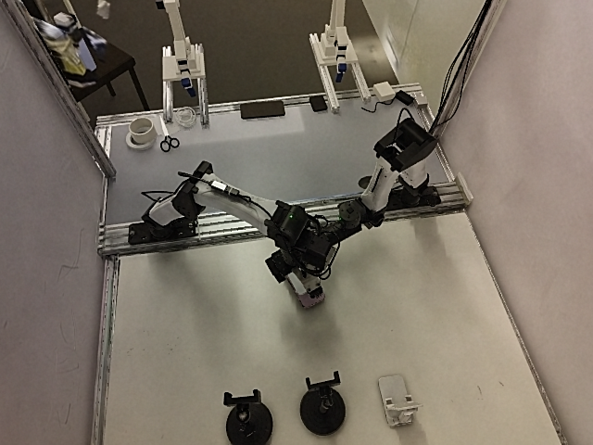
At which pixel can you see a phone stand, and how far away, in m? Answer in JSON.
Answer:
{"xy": [389, 390], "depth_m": 1.029}

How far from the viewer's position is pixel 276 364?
1065 millimetres

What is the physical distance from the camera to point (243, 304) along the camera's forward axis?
3.767ft

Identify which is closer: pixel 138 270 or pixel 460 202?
pixel 138 270

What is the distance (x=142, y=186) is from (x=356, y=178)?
723 millimetres

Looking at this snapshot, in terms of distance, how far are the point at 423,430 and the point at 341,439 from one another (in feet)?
0.68

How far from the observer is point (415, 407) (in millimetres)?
904

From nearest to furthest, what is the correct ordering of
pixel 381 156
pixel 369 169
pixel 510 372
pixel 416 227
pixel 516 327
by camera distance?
pixel 381 156 → pixel 510 372 → pixel 516 327 → pixel 416 227 → pixel 369 169

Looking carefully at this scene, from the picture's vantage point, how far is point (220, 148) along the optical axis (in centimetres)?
143.5

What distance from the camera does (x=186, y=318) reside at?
3.688 ft

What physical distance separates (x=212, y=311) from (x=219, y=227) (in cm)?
26.8

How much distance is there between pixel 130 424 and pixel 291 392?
0.40 m

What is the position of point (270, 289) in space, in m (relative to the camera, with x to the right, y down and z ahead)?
(-0.077, 0.196, 1.173)

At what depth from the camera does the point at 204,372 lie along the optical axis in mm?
1052

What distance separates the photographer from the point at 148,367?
1.05 meters

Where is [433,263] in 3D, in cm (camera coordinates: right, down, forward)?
(41.7, 12.6, 122.6)

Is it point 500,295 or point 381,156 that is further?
point 500,295

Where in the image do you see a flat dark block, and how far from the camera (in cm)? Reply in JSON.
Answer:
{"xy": [271, 111], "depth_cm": 152.0}

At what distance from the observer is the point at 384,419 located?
3.291 feet
